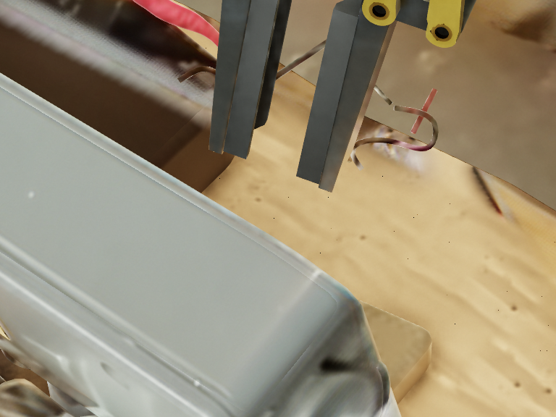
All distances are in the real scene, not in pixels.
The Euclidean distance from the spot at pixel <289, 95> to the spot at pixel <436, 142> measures 54.6 centimeters.
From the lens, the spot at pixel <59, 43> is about 77.6 centimeters away.
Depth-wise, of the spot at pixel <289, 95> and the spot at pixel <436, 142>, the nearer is the spot at pixel <289, 95>.
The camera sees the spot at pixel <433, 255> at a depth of 76.8 centimeters.
